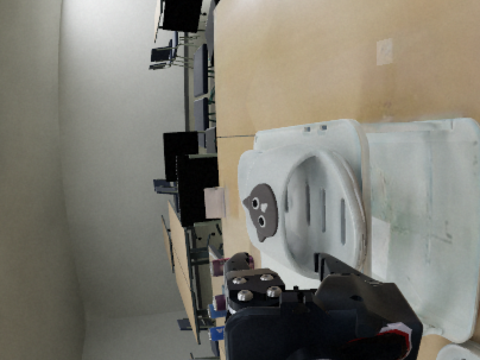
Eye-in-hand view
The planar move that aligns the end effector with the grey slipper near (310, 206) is 0.024 meters right and 0.003 meters up.
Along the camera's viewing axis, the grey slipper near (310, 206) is 0.299 meters out.
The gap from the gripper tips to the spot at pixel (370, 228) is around 0.084 meters.
